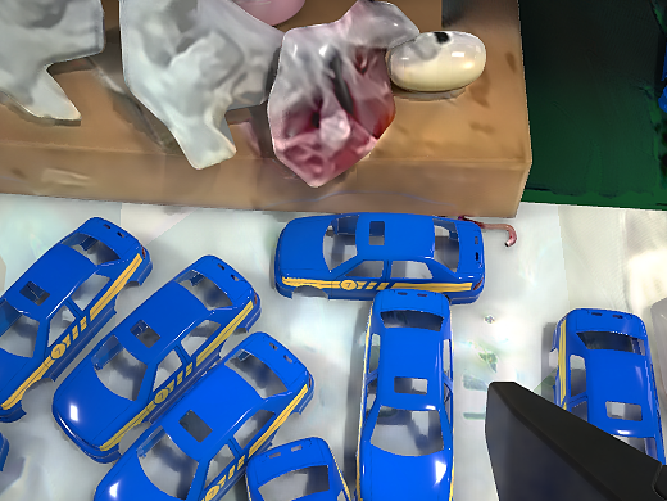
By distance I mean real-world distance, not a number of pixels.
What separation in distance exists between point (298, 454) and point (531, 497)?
0.274 meters

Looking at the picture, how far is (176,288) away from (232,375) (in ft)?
0.212

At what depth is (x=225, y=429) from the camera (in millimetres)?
350

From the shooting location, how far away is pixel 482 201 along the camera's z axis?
1.479 ft

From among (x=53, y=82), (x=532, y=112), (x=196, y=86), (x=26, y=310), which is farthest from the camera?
(x=532, y=112)

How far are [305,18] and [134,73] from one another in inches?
5.66

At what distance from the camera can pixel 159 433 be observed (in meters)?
0.380

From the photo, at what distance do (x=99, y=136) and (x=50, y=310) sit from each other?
0.120 metres

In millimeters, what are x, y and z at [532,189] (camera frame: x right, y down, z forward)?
(141, -43, 487)

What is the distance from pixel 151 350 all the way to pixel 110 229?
9.7cm

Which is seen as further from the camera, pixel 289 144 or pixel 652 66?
pixel 652 66

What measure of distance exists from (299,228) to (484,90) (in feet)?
0.500

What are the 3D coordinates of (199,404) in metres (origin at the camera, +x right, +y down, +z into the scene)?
(-0.069, 0.079, 0.357)

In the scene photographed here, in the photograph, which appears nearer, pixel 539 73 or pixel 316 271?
pixel 316 271

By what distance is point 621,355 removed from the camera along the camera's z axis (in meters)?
0.368

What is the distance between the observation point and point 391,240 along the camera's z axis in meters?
0.409

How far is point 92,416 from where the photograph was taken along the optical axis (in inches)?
14.62

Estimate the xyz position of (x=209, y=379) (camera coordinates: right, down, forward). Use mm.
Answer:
(-65, 68, 364)

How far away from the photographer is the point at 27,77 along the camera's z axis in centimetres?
44.5

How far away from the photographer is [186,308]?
0.387 metres

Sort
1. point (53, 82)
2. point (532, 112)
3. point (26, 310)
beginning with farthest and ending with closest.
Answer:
point (532, 112) > point (53, 82) > point (26, 310)

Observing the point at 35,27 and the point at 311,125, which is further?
the point at 35,27

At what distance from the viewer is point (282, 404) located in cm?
36.8
